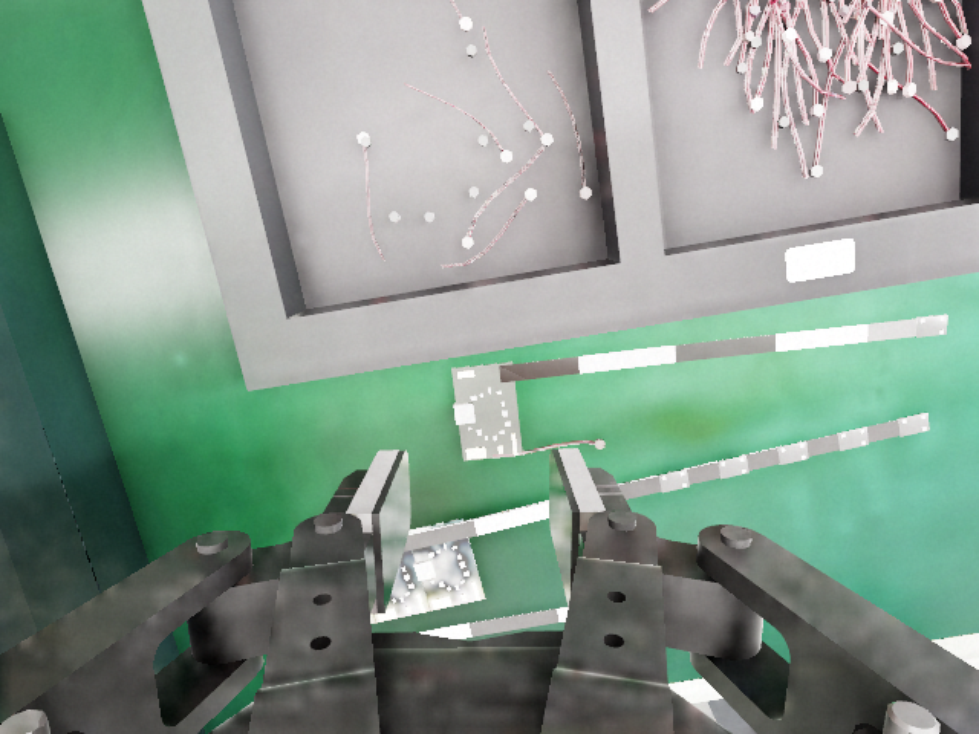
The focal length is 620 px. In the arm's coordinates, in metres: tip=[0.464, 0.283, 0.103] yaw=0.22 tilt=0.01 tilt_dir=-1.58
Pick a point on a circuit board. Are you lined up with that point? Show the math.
Circuit board: at (484, 410)
Spot straight below the gripper: (482, 403)
Gap right in the picture ≈ 0.001 m
Gap up in the picture ≈ -0.002 m
Picture right, in the arm's axes = (cos(yaw), sin(yaw)) = (cos(0.22), sin(0.22)) = (0.976, 0.218)
Picture up, in the arm's axes = (-sin(yaw), cos(yaw)) = (-0.218, 0.976)
Move = gap right · picture right + gap up · picture up = 0.001 · (0.976, 0.218) + (-0.002) · (-0.218, 0.976) = (0.001, -0.002) m
Goal = tip + move = (0.464, 0.283) + (0.001, -0.002) = (0.465, 0.281) m
Length of the move = √(0.001² + (-0.002)²) = 0.002 m
Lined up (within 0.02 m)? 0.002 < 0.02, so yes
